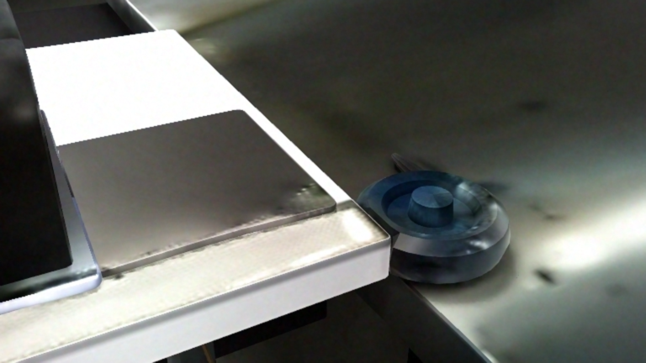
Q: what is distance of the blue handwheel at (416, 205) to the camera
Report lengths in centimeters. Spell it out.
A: Forty-four centimetres.
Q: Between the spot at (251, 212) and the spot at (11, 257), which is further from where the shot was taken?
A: The spot at (251, 212).
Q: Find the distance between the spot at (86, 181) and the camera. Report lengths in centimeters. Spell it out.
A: Forty-seven centimetres.
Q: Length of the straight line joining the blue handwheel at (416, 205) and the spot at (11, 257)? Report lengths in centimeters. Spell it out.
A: Twenty-six centimetres.
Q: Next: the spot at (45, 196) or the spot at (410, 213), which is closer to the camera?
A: The spot at (45, 196).
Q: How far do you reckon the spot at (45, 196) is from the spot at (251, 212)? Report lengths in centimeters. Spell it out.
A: Fourteen centimetres.
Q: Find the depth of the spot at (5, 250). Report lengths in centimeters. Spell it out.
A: Thirty-six centimetres.
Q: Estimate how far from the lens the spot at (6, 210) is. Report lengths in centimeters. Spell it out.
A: Thirty-five centimetres.
